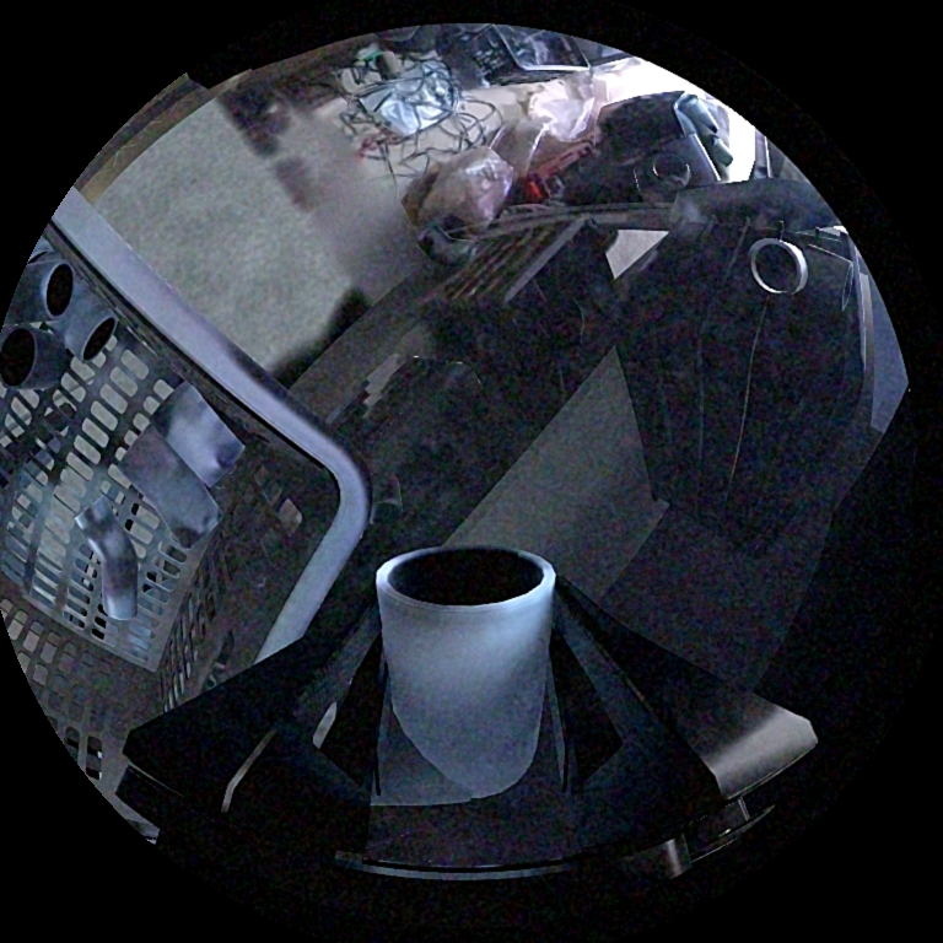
* **TCP advance needed to reach the grey plastic basket at [171, 341]:** 0.015 m
* **the grey plastic basket at [171, 341] lateral offset from the jaws:** left 0.097 m
* **wrist-cam vertical offset from the tool axis to the grey plastic basket at [171, 341]:** up 0.082 m
